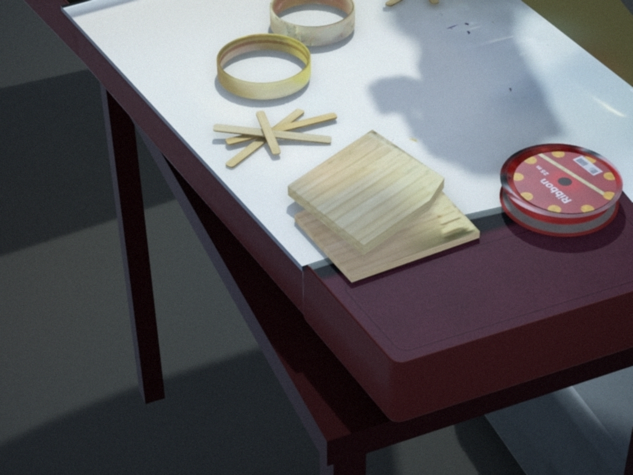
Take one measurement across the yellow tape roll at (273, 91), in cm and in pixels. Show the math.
Actual size: about 9.4 cm
Edge pixels: (217, 66), (311, 66)
Size in the image = 311 - 217 = 94 px
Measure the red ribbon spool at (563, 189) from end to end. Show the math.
Actual size: about 10.6 cm
Edge pixels: (500, 188), (622, 191)
Size in the image = sqrt((622 - 500)^2 + (191 - 188)^2) = 122 px
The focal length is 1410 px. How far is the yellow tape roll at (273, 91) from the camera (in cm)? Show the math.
Distance from the camera = focal length * actual size / size in the image = 1410 * 9.4 / 94 = 141.0 cm
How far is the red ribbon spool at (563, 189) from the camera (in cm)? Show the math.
Distance from the camera = focal length * actual size / size in the image = 1410 * 10.6 / 122 = 122.5 cm
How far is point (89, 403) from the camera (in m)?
2.046
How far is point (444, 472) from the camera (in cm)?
193.8
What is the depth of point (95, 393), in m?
2.062
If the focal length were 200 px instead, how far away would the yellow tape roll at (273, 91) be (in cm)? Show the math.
Distance from the camera = focal length * actual size / size in the image = 200 * 9.4 / 94 = 20.0 cm
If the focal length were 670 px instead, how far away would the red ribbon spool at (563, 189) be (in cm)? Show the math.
Distance from the camera = focal length * actual size / size in the image = 670 * 10.6 / 122 = 58.2 cm
